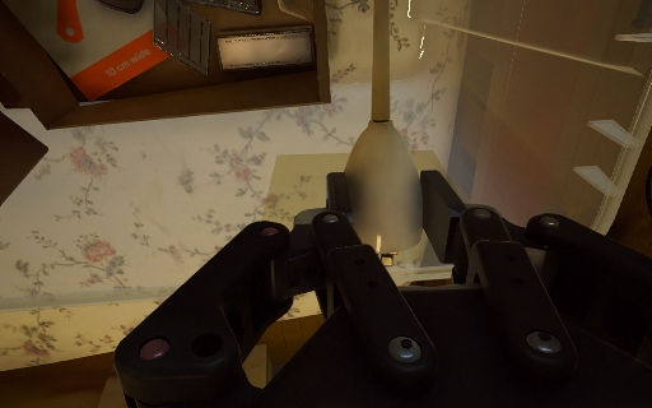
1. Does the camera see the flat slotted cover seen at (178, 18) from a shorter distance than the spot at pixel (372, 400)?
No.
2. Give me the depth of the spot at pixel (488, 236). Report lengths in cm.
About 11.5 centimetres.
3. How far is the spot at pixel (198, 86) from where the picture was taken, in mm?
About 432 millimetres.
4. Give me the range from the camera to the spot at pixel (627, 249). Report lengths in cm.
About 10.9 centimetres.
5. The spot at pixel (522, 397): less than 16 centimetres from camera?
Yes.
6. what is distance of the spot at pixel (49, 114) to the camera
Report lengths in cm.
About 36.3 centimetres.
